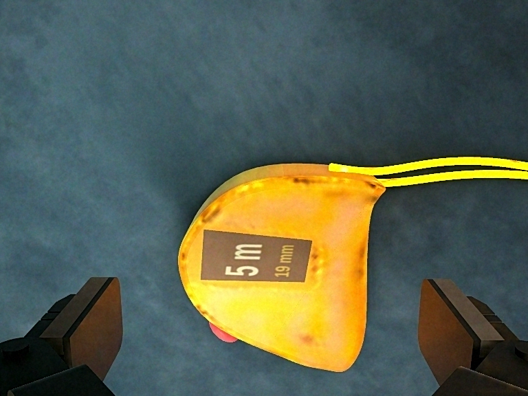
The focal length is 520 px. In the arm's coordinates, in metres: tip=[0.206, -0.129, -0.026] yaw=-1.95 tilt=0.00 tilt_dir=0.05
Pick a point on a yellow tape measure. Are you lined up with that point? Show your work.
Yellow tape measure: at (287, 284)
Where the gripper would land: (269, 266)
Offset right in the image: about 0.006 m
Offset up in the image: about -0.007 m
Image right, in the arm's axes = (cos(yaw), sin(yaw)) = (cos(-1.95), sin(-1.95)) = (-0.370, -0.929)
Image up, in the arm's axes = (-sin(yaw), cos(yaw)) = (0.929, -0.370)
Move = offset right * image right + offset up * image up = 0.006 * (-0.370, -0.929) + (-0.007) * (0.929, -0.370) = (-0.009, -0.003) m
Goal = tip + move = (0.206, -0.129) + (-0.009, -0.003) = (0.197, -0.132) m
Distance to move = sqrt((-0.009)^2 + (-0.003)^2) = 0.009 m
Lined up (within 0.02 m)? 0.009 < 0.02, so yes
